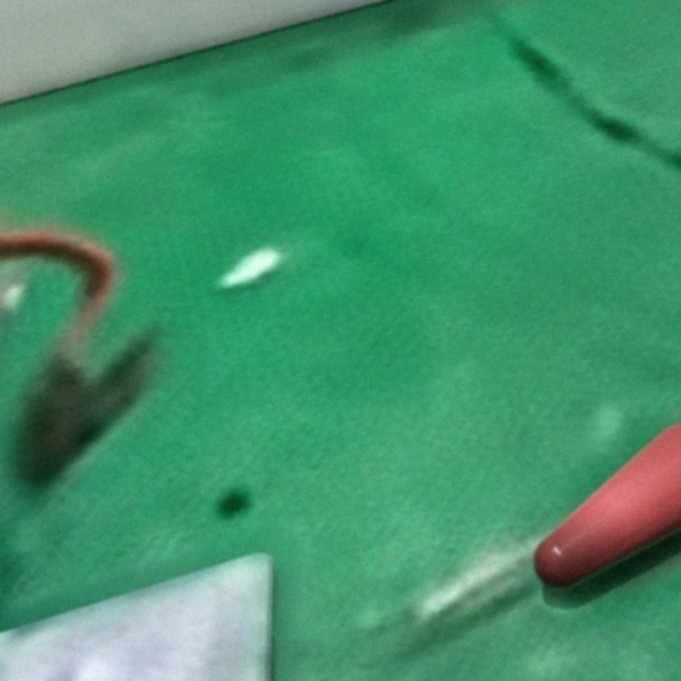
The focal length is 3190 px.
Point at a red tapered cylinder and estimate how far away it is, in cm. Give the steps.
Pixel: (666, 487)
Endpoints: (606, 482), (659, 541)
Apparent size = sqrt((659 - 606)^2 + (541 - 482)^2) = 79 px
Real size ≈ 1.2 cm
Depth = focal length * real size / apparent size = 3190 * 1.2 / 79 = 48.5 cm
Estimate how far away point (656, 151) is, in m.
0.537
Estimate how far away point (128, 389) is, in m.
0.509
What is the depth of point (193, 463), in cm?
49.4
